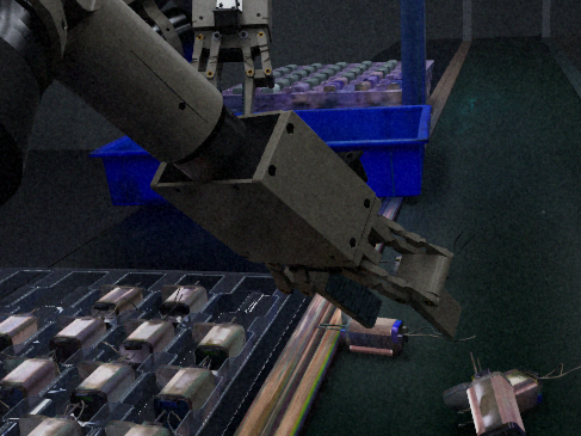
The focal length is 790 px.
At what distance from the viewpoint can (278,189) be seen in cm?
35.7

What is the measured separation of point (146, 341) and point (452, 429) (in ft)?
0.748

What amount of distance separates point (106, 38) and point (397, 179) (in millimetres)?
702

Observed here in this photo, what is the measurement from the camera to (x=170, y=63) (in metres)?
0.338

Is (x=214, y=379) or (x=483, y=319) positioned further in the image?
(x=483, y=319)

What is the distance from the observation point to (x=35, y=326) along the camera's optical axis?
63.8cm

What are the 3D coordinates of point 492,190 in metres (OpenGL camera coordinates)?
(0.266, 0.036, -1.032)

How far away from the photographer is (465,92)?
75.56 inches

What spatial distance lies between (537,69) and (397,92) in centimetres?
109.3

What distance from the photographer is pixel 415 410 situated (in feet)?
1.702

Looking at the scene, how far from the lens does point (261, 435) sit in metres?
0.495

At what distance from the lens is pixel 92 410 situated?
20.19 inches

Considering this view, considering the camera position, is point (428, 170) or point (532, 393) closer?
point (532, 393)

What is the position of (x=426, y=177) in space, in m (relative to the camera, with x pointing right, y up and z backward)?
(0.194, 0.058, -1.123)

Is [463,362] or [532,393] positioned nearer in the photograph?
[532,393]

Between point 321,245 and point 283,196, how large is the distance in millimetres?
43

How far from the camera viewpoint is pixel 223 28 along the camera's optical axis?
812mm
